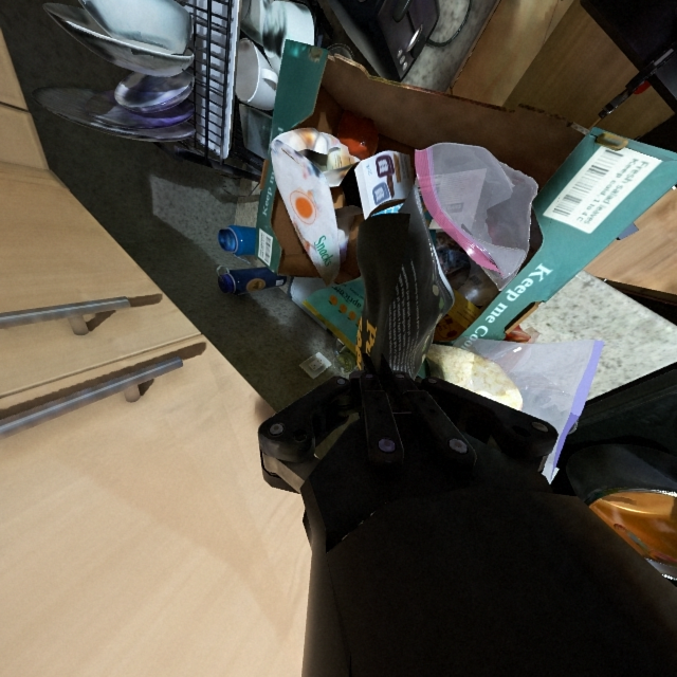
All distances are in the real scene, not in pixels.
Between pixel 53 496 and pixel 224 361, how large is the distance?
0.148 metres

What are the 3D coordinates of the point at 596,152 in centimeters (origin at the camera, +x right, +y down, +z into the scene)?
(30.2, -21.8, 23.8)

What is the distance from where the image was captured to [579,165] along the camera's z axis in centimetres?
24.7

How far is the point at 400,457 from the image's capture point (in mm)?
68

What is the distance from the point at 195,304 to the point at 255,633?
0.753 metres

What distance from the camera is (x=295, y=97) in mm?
380

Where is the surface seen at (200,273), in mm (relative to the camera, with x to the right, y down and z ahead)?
(-536, -253, 789)

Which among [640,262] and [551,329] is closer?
[551,329]

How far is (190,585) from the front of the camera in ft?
0.435

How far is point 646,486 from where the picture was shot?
0.398 metres

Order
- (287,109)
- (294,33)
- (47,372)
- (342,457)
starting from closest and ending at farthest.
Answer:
(342,457) < (47,372) < (287,109) < (294,33)

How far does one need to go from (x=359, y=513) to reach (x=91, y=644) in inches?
7.19

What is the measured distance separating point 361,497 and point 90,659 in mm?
183

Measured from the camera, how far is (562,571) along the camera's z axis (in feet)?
0.092

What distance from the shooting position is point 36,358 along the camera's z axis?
174 millimetres

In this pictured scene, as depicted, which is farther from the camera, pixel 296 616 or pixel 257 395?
pixel 257 395

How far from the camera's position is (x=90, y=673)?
10.2 cm

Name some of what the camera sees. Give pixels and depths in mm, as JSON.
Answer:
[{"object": "shallow bowl", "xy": [87, 32], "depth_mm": 335}, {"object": "white snack package", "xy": [309, 196], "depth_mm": 391}, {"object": "plastic zip bag", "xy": [486, 230], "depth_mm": 396}]
